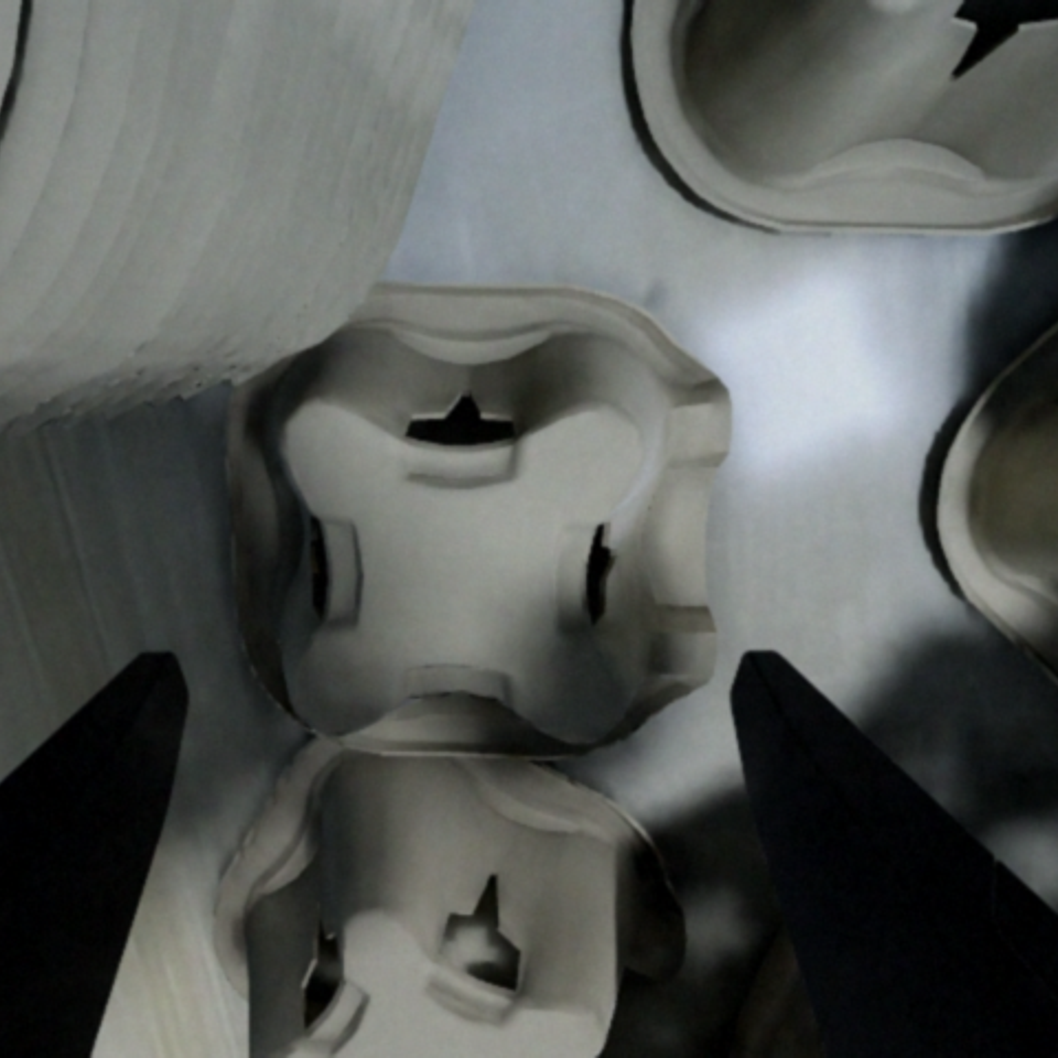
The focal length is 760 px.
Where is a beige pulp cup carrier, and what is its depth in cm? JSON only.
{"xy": [503, 638], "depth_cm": 13.3}
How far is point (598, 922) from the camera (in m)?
0.17
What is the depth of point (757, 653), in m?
0.10
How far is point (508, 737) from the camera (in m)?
0.18
